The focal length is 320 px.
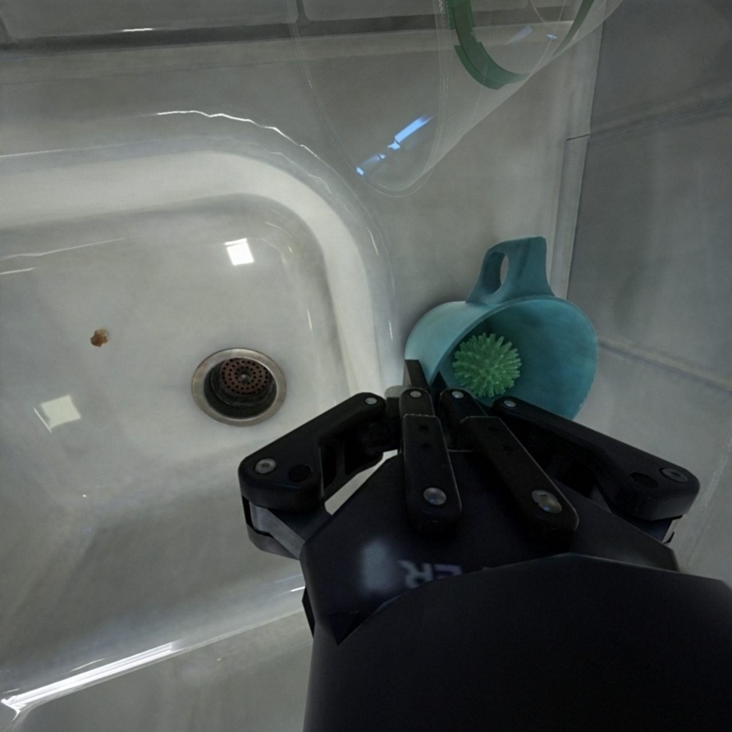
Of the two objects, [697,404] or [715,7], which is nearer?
[715,7]

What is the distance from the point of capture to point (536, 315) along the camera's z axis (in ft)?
0.558

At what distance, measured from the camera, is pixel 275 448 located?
94 mm

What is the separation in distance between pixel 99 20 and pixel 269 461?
18.0 centimetres

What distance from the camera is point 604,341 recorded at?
194mm

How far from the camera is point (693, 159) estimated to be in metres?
0.134

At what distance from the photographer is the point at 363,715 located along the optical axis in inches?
1.40

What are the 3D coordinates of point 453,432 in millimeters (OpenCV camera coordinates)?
(35, 27, 128)

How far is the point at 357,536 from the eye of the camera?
70 mm

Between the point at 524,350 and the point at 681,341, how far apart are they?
0.069m

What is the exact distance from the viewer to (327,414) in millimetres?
111

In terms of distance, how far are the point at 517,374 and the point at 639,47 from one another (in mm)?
159

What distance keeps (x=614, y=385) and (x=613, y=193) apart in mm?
108

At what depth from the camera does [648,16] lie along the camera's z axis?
5.41 inches

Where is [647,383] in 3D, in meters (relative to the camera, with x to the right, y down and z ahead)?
(0.153, 0.009, 0.174)

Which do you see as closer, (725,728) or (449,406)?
(725,728)

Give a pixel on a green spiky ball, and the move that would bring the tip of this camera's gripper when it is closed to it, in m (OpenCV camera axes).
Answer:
(497, 363), offset (0.051, -0.007, 0.016)

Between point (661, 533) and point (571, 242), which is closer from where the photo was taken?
point (661, 533)
